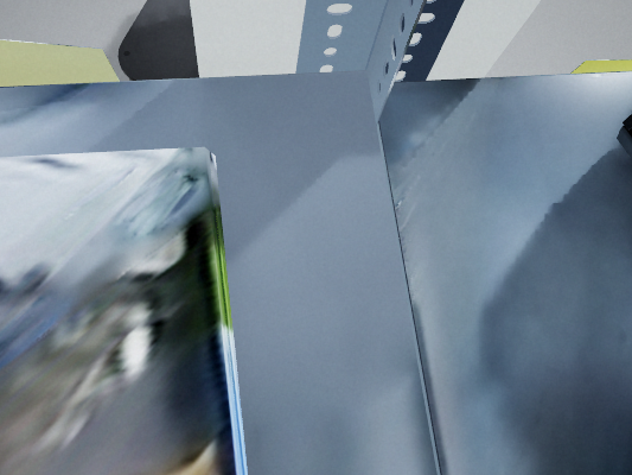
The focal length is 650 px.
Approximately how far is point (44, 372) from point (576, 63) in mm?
2104

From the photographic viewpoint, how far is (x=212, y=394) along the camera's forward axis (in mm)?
288

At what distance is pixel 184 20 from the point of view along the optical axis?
1474 millimetres

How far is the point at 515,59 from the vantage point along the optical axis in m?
2.045

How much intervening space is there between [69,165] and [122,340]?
92 millimetres

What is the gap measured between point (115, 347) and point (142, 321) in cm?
1.6

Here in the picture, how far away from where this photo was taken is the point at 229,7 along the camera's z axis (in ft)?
1.164

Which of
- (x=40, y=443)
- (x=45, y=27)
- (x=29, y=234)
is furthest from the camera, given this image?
(x=45, y=27)

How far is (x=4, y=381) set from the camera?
0.280 meters

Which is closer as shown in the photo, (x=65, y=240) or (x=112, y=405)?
(x=112, y=405)

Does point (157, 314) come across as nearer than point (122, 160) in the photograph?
Yes

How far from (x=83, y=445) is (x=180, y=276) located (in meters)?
0.084

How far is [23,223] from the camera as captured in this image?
1.000 feet

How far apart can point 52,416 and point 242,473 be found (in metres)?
0.085

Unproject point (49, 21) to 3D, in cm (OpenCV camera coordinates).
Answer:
(-78.4, -63.2, 190.3)

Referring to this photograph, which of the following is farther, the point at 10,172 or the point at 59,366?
the point at 10,172

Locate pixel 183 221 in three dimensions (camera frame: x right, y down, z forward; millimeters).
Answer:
(-64, -8, 315)

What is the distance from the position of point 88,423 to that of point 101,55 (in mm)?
216

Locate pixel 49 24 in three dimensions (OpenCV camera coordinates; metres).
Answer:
(-0.783, -0.624, 1.901)

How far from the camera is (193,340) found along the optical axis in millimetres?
296

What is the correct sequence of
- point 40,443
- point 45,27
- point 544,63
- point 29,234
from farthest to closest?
1. point 544,63
2. point 45,27
3. point 29,234
4. point 40,443

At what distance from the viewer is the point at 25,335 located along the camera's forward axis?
11.32 inches

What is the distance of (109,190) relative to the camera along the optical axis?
0.316m
